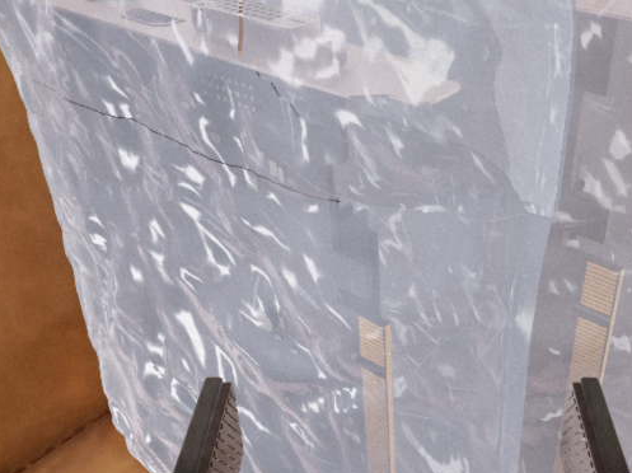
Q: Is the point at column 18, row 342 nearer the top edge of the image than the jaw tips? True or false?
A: True.
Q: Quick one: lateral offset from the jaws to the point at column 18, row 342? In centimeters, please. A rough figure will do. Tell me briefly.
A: Taken left-right from the claw, the point at column 18, row 342 is located 12 centimeters left.
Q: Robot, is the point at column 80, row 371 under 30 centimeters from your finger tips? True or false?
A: true
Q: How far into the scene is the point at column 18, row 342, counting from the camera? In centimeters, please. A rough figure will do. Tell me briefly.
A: In camera coordinates, the point at column 18, row 342 has a depth of 23 centimeters.
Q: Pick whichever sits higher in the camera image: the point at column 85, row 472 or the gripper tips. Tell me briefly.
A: The gripper tips are higher in the camera image.
